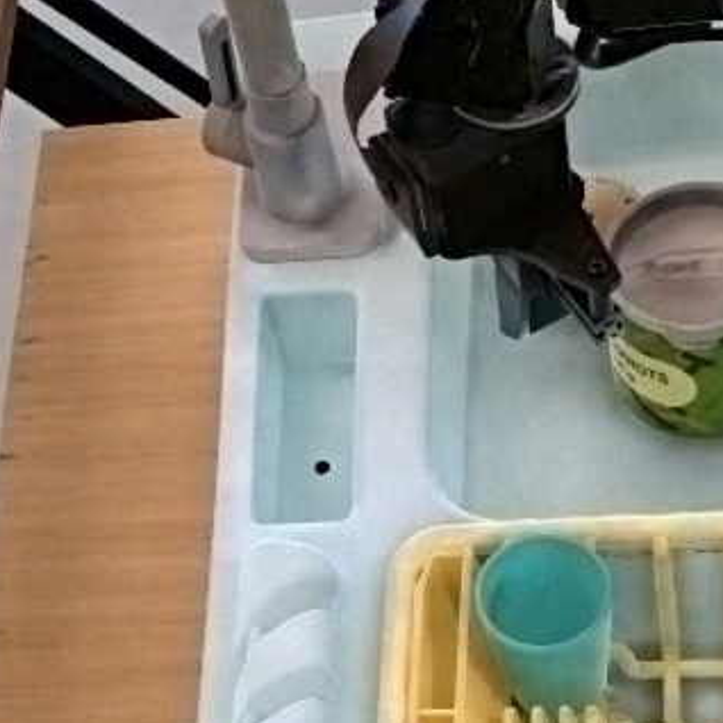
> What's the z-distance of the teal cup at pixel (521,580) from the camera?
29.8 in
> Is distance camera to the green can at pixel (665,399) smaller than 20 in? (yes/no)
no
> Would you say pixel (296,571) lies more than 10 in from where the camera is? (yes/no)
yes
